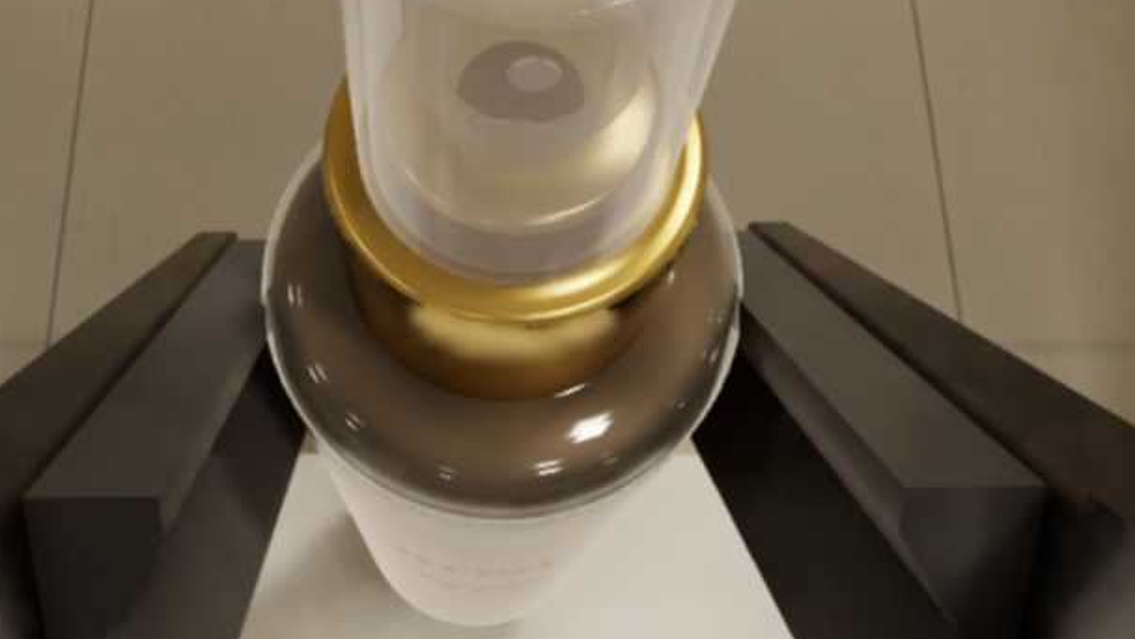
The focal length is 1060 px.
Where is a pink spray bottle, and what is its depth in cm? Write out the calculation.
Pixel: (572, 383)
Edge pixels: (267, 336), (723, 380)
Apparent span = √((723 - 267)² + (380 - 336)²) = 458 px
Actual span ≈ 3.8 cm
Depth = focal length · actual span / apparent span = 1060 · 3.8 / 458 = 8.8 cm
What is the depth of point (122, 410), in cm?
7.0
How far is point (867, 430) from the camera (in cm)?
6.4
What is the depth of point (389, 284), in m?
0.069
